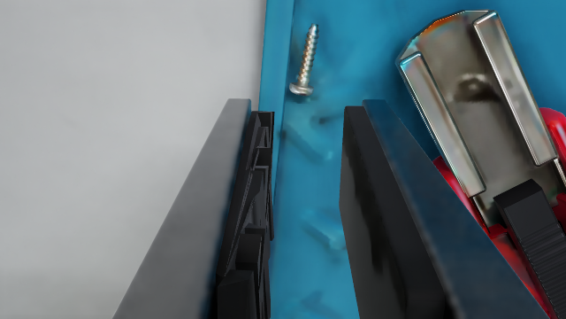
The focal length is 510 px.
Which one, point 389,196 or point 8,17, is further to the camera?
point 8,17

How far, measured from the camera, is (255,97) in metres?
0.110

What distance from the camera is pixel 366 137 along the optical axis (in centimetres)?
6.9

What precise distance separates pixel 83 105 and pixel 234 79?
1.34 inches

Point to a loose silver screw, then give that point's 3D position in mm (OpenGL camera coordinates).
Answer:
(308, 51), at (5, 21, -99)

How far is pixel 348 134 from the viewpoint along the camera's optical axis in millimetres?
76

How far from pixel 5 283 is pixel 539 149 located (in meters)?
0.130

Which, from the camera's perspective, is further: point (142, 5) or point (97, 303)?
point (97, 303)

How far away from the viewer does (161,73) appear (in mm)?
108

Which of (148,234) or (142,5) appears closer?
(142,5)

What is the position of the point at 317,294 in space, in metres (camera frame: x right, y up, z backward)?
(0.009, -0.034, -0.127)

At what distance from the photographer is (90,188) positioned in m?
0.119

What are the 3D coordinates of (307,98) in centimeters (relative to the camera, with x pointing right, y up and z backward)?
(0.5, 1.3, -10.6)

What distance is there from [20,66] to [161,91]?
30 mm

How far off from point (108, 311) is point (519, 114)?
0.110m

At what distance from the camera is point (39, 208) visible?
122mm

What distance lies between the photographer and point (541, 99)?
0.106 meters

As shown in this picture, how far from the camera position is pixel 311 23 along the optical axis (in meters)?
0.098
